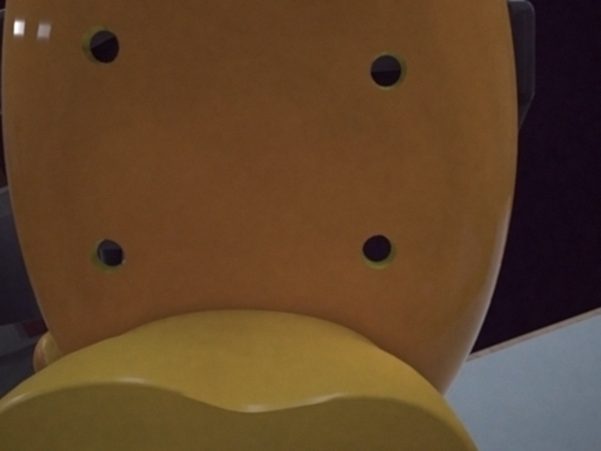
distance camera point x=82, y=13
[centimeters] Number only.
6
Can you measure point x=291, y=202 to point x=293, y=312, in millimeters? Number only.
13
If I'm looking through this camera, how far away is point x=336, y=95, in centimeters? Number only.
6
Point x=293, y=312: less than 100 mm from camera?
Yes
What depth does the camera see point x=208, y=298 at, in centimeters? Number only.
7
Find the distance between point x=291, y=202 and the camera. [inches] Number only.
3
